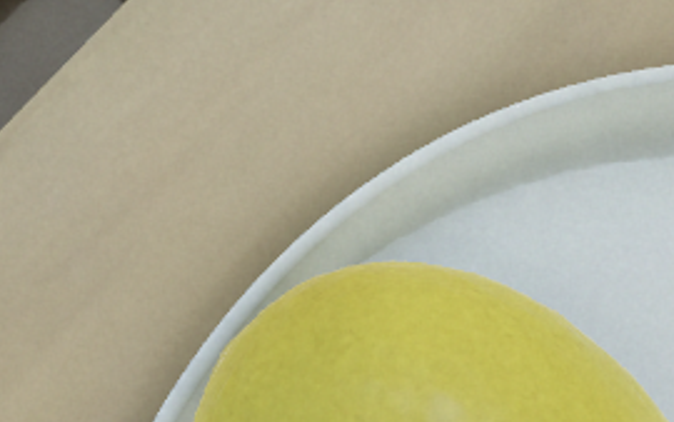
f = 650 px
<question>Is the separation between the spot at pixel x=550, y=335 and the camera under 10 cm?</question>
<answer>yes</answer>
<question>How far does the camera sit from the spot at pixel x=475, y=268 in centimeters?</question>
<answer>13.7</answer>
<question>does the spot at pixel x=475, y=260 exceed 9.6 cm in distance from the camera</question>
<answer>yes</answer>
<question>Quick one: depth of the spot at pixel x=158, y=133 in centimeters?</question>
<answer>14.7</answer>
